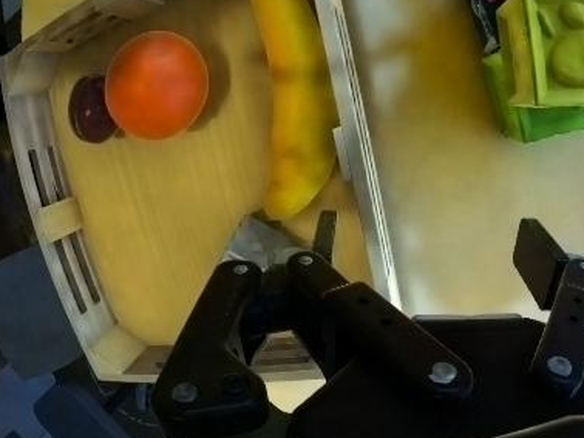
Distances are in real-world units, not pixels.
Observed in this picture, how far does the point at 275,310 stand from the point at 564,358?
3.10 inches

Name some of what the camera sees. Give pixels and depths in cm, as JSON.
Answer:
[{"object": "round reddish fruit", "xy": [141, 94], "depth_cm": 22.7}, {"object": "yellow green block", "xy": [549, 31], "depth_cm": 13.5}, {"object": "yellow banana", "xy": [294, 42], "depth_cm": 22.4}]

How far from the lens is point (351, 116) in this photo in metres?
0.218

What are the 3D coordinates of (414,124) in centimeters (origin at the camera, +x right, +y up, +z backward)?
(8.1, 6.4, -26.1)

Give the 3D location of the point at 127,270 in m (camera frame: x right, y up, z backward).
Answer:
(-0.151, -0.046, -0.354)

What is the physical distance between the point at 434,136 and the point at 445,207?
0.050m

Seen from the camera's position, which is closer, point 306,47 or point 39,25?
point 306,47

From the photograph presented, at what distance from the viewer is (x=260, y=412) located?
7.5 centimetres

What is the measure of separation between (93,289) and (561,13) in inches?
16.07

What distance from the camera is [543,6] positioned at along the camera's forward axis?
13.4cm

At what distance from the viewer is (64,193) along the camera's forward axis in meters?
0.339

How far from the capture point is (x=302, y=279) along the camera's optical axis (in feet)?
0.367

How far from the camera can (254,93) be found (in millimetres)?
279

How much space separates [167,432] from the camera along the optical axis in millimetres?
73

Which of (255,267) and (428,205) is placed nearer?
(255,267)

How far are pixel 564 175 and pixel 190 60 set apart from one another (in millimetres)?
260

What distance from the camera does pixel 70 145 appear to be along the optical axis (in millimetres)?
335
